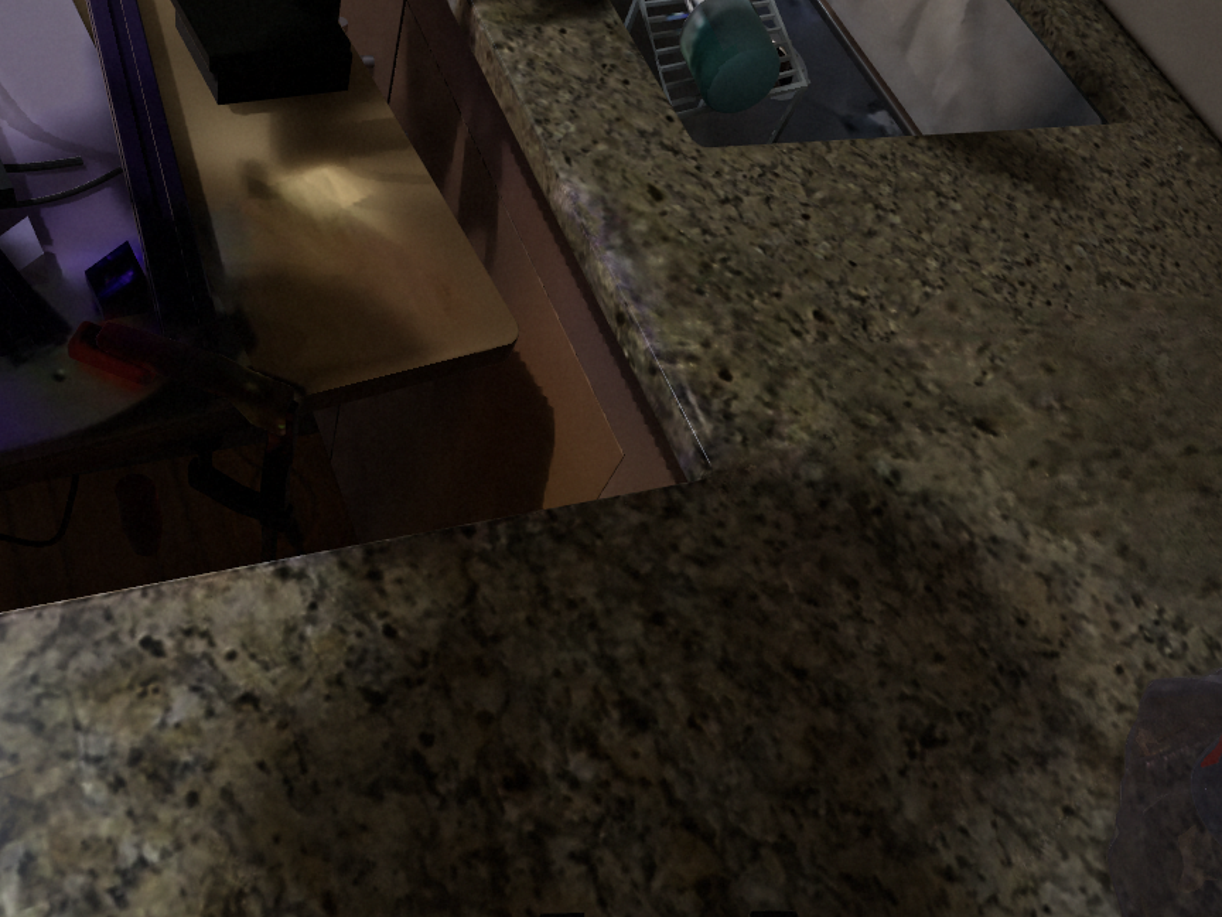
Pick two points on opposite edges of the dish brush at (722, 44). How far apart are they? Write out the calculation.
Actual size ~ 5.1 cm
Opposite edges: (686, 61), (763, 25)
Apparent size = sqrt((763 - 686)**2 + (61 - 25)**2) = 85 px
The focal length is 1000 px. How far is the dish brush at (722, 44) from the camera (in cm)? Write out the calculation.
Depth = focal length * actual size / apparent size = 1000 * 5.1 / 85 = 60.0 cm
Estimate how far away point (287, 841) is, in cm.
32.8
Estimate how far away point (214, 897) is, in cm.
31.4
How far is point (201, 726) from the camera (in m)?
0.337
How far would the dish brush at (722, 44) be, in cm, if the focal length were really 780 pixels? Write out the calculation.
Depth = focal length * actual size / apparent size = 780 * 5.1 / 85 = 46.8 cm
